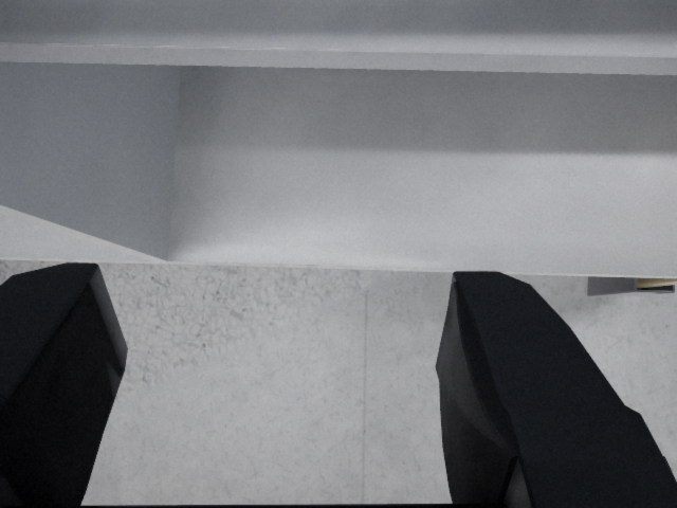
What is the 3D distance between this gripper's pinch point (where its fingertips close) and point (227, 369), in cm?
35.2

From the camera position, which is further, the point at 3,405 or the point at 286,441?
the point at 286,441

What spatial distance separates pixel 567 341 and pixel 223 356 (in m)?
0.38

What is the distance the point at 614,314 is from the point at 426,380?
144 millimetres

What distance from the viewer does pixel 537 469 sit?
2.31 inches

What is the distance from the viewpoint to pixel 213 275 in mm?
441

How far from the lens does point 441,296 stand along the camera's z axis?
43.6 centimetres

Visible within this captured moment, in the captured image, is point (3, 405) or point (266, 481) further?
point (266, 481)

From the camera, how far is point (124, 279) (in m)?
0.44

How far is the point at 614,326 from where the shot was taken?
0.43 meters

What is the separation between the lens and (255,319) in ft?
1.43

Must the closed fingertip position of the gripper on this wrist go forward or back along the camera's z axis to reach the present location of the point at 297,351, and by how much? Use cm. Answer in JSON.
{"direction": "forward", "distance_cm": 33.7}

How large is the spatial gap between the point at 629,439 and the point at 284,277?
1.263ft

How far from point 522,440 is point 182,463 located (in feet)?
1.34

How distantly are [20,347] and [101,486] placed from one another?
1.340 feet

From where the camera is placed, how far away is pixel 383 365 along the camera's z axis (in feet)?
1.42

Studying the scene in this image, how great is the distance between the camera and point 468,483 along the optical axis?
7.4cm

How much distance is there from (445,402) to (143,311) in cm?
38.7

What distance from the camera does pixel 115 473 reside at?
428 millimetres

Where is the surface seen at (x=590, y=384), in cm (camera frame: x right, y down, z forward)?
(2.9, 1.5, 6.8)

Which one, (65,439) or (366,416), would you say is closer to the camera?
(65,439)

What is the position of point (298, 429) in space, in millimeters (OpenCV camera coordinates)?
(-28, 126, 428)

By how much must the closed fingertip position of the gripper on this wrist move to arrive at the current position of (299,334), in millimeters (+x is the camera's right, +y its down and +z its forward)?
(-19, 52, 338)

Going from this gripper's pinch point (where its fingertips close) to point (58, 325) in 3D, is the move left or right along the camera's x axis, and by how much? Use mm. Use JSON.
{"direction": "left", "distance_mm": 27}

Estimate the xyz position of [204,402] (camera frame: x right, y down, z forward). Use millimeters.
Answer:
(-97, 107, 432)
